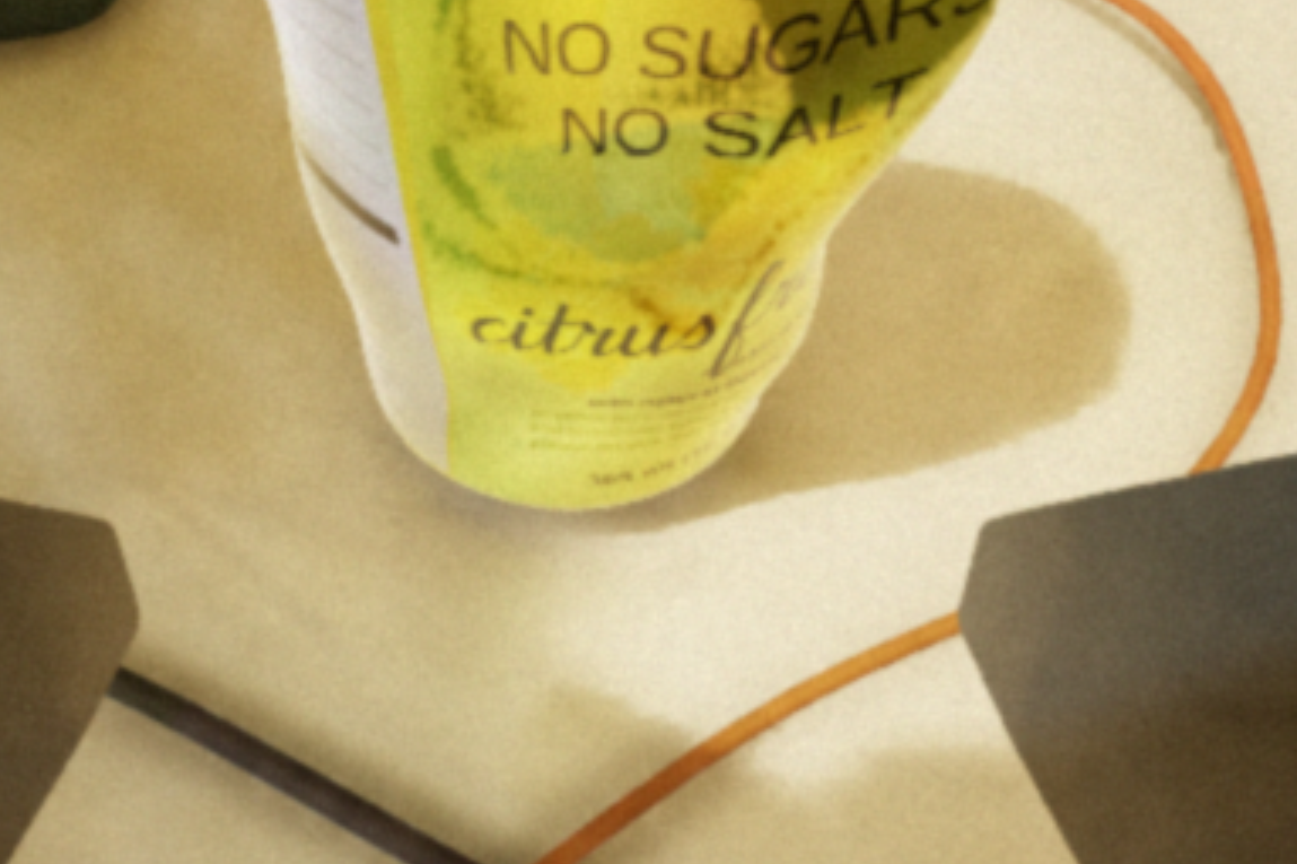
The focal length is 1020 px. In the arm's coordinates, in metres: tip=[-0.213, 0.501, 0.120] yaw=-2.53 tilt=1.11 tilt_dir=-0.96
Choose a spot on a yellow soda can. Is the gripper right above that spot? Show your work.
Yellow soda can: at (695, 42)
Going straight down, the gripper lands at: (556, 755)
Error right in the picture ≈ 0.013 m
Error up in the picture ≈ 0.038 m
Picture right, in the arm's axes = (cos(yaw), sin(yaw)) = (cos(-2.53), sin(-2.53)) = (-0.819, -0.574)
Picture up, in the arm's axes = (-sin(yaw), cos(yaw)) = (0.574, -0.819)
Move = error right × picture right + error up × picture up = 0.013 × (-0.819, -0.574) + 0.038 × (0.574, -0.819) = (0.011, -0.039) m
Target = tip + move = (-0.213, 0.501) + (0.011, -0.039) = (-0.202, 0.462) m
Length of the move = √(0.011² + (-0.039)²) = 0.041 m
Lined up (within 0.02 m)? 0.041 ≥ 0.02, so no
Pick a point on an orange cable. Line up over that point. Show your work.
Orange cable: at (634, 801)
Going straight down, the gripper lands at: (556, 755)
Error right in the picture ≈ 0.011 m
Error up in the picture ≈ -0.007 m
Picture right, in the arm's axes = (cos(yaw), sin(yaw)) = (cos(-2.53), sin(-2.53)) = (-0.819, -0.574)
Picture up, in the arm's axes = (-sin(yaw), cos(yaw)) = (0.574, -0.819)
Move = error right × picture right + error up × picture up = 0.011 × (-0.819, -0.574) + (-0.007) × (0.574, -0.819) = (-0.013, -0.001) m
Target = tip + move = (-0.213, 0.501) + (-0.013, -0.001) = (-0.226, 0.500) m
Length of the move = √((-0.013)² + (-0.001)²) = 0.013 m
Already lined up (within 0.02 m)? 0.013 < 0.02, so yes
